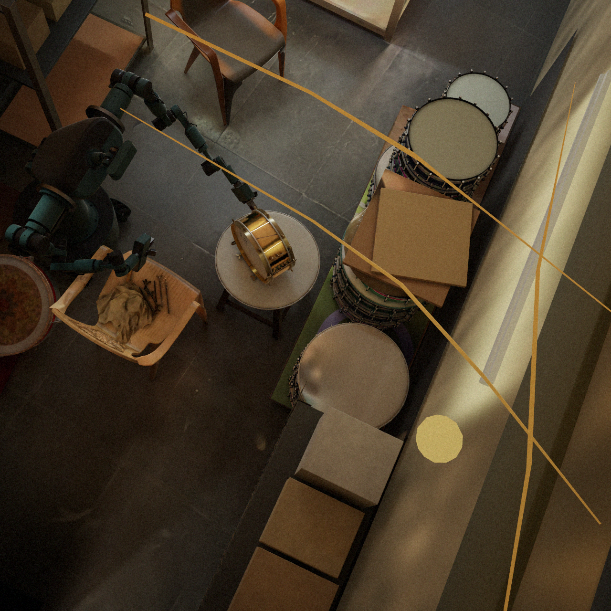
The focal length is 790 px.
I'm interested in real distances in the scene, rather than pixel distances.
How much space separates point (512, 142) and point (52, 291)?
252.7 centimetres

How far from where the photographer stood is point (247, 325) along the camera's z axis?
13.559 feet

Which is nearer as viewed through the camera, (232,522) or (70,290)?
(70,290)

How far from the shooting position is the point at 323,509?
2909 millimetres

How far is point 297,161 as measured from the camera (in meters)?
4.438

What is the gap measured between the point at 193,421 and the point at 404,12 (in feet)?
9.099

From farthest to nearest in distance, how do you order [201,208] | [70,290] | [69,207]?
[201,208], [70,290], [69,207]

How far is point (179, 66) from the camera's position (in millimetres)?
4535

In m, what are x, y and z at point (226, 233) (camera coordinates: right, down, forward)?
(-0.375, -0.341, 3.744)

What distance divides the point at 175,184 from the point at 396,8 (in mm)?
1596

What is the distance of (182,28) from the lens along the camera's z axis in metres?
3.917

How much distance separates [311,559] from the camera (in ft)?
9.361

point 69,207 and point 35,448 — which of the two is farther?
point 35,448

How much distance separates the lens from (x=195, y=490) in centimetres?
386.4

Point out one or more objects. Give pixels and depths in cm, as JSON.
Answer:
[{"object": "beige cloth rag", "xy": [125, 301], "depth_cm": 366.8}, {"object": "stool", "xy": [278, 319], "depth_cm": 388.8}, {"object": "brass snare drum", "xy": [259, 234], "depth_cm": 342.6}]

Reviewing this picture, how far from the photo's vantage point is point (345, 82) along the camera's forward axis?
461.9 centimetres

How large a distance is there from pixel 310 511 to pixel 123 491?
1300 millimetres

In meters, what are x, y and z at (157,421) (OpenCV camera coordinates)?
(-0.739, 0.579, 3.942)
